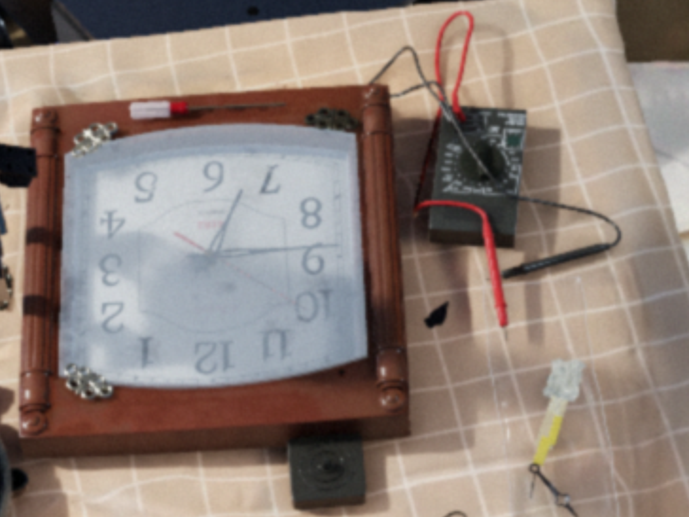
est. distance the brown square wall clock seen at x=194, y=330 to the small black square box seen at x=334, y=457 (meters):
0.15
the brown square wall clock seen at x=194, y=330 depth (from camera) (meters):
1.92
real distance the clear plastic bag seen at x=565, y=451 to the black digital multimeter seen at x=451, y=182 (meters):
0.26
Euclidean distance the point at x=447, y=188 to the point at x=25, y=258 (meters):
0.34
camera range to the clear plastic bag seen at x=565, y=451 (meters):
1.87
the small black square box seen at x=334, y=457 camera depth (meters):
1.87
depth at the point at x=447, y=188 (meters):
2.00
